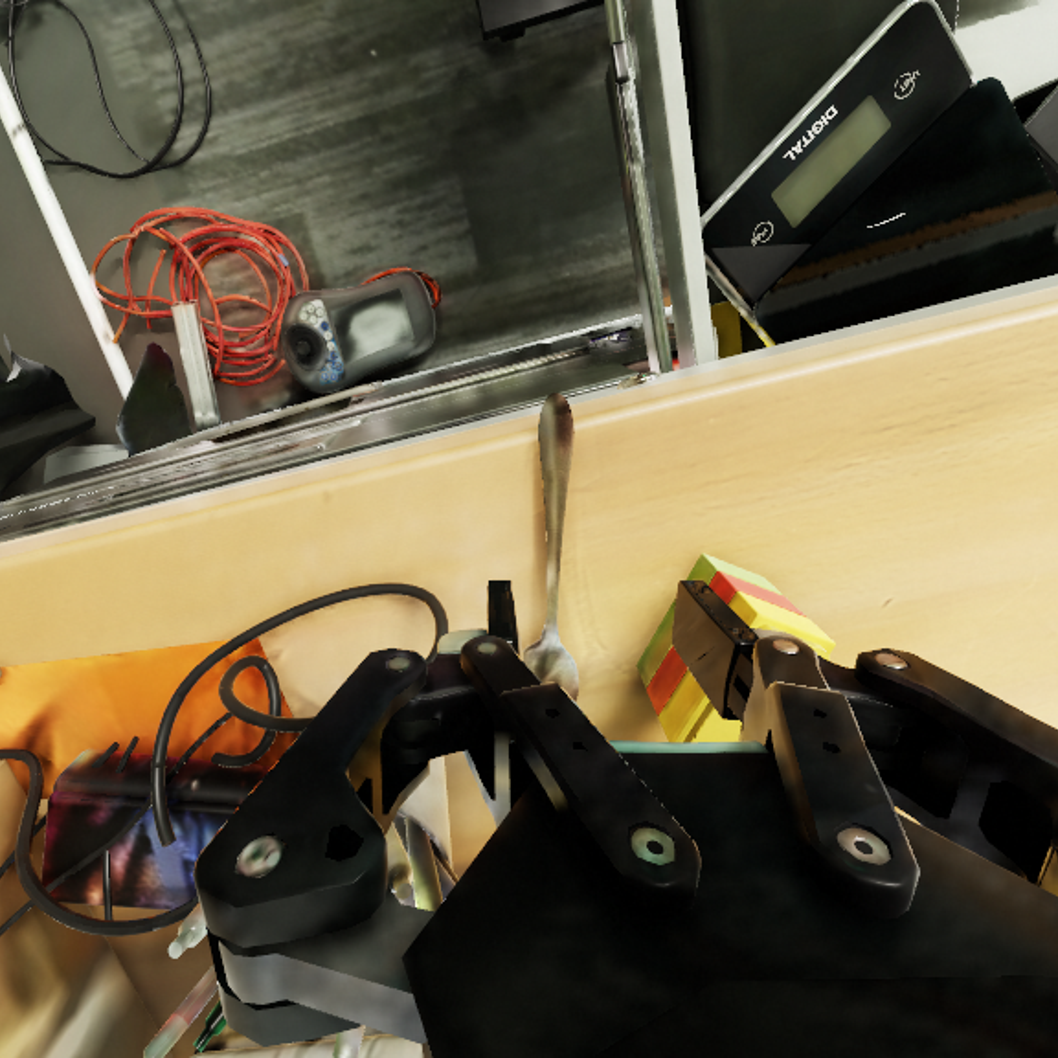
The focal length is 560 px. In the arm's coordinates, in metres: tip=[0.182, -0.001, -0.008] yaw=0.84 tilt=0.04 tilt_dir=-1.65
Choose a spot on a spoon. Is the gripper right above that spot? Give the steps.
Spoon: pixel (557, 471)
Going straight down, the gripper lands at: (561, 520)
Gap right in the image ≈ -0.002 m
Gap up in the image ≈ 0.021 m
Image right, in the arm's axes = (cos(yaw), sin(yaw)) = (cos(0.84), sin(0.84)) = (0.667, 0.745)
Image up, in the arm's axes = (-sin(yaw), cos(yaw)) = (-0.745, 0.667)
Move = gap right × image right + gap up × image up = -0.002 × (0.667, 0.745) + 0.021 × (-0.745, 0.667) = (-0.017, 0.013) m
Target = tip + move = (0.182, -0.001) + (-0.017, 0.013) = (0.165, 0.012) m
Distance to move = √((-0.017)² + 0.013²) = 0.021 m
Lined up (within 0.02 m)? 0.021 ≥ 0.02, so no
